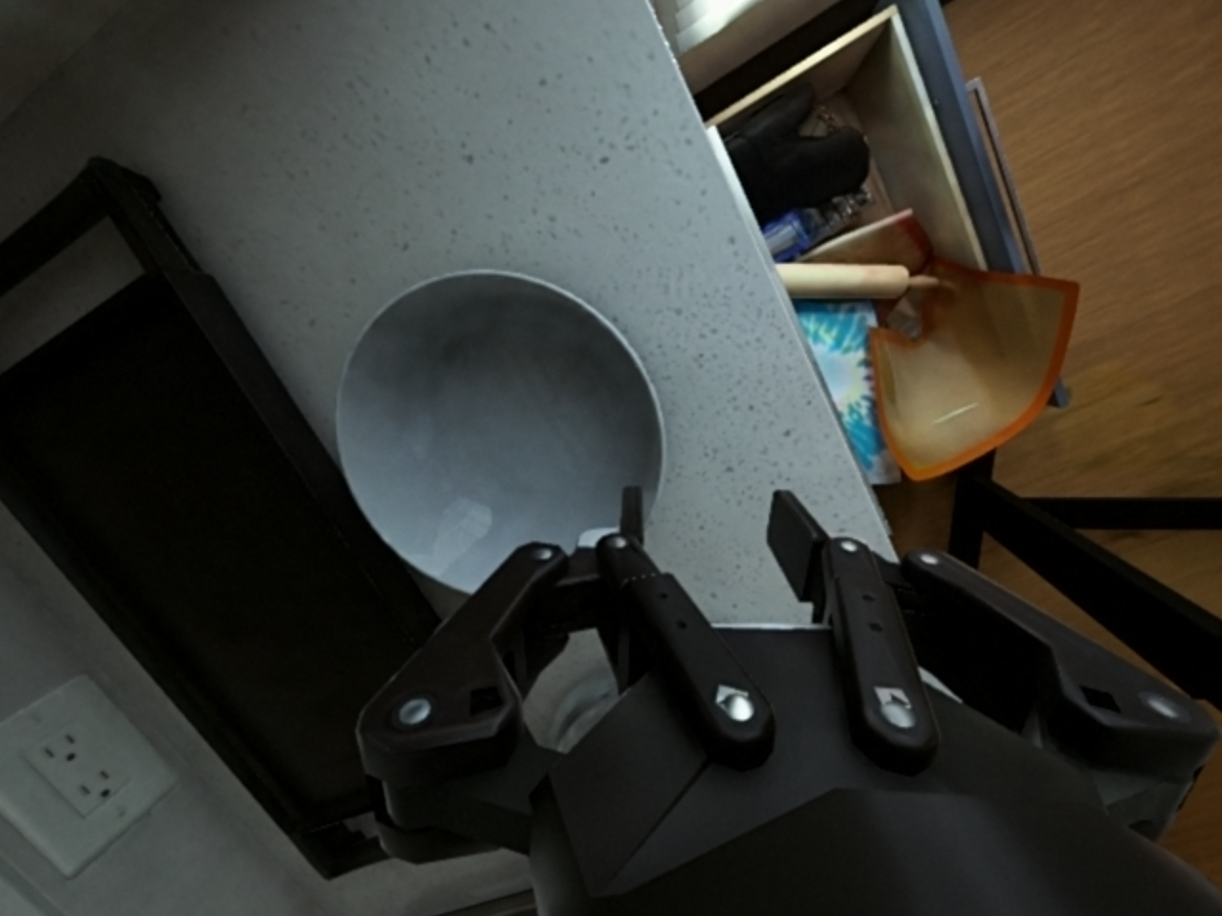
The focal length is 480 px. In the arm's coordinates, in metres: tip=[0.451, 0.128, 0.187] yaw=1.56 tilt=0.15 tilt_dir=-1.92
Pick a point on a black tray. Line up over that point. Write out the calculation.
Black tray: pixel (209, 515)
Going straight down, the gripper lands at: (698, 427)
Error right in the image ≈ -0.336 m
Error up in the image ≈ -0.080 m
Image right, in the arm's axes = (cos(yaw), sin(yaw)) = (cos(1.56), sin(1.56)) = (0.011, 1.000)
Image up, in the arm's axes = (-sin(yaw), cos(yaw)) = (-1.000, 0.011)
Move = error right × image right + error up × image up = -0.336 × (0.011, 1.000) + (-0.080) × (-1.000, 0.011) = (0.076, -0.337) m
New position = tip + move = (0.451, 0.128) + (0.076, -0.337) = (0.527, -0.209) m
Distance to move = √(0.076² + (-0.337)²) = 0.345 m
Lined up before moving (within 0.02 m)? 0.345 ≥ 0.02, so no
